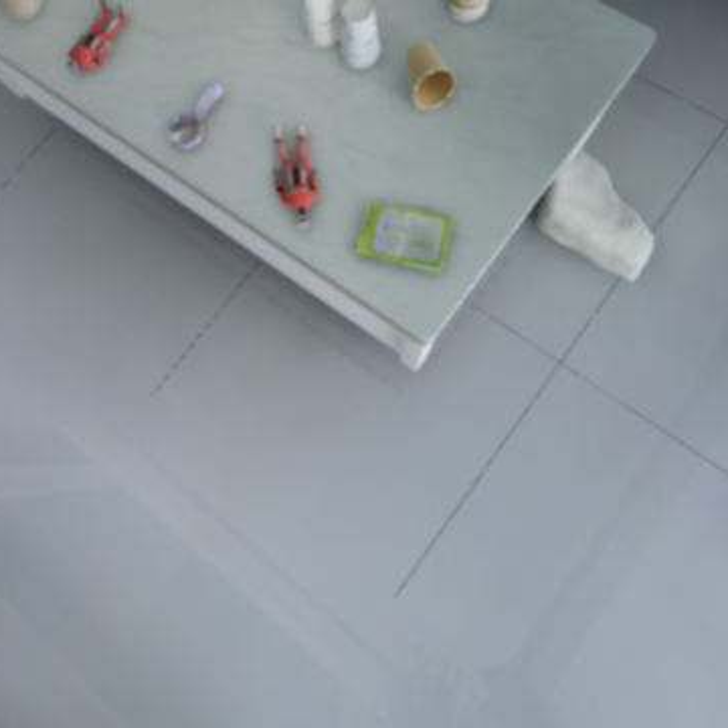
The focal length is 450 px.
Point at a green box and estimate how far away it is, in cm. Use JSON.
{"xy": [417, 237], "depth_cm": 73.5}
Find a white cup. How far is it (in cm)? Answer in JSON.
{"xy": [354, 49], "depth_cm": 78.9}
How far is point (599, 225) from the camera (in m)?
1.085
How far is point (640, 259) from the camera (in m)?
1.108
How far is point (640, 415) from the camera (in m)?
1.096
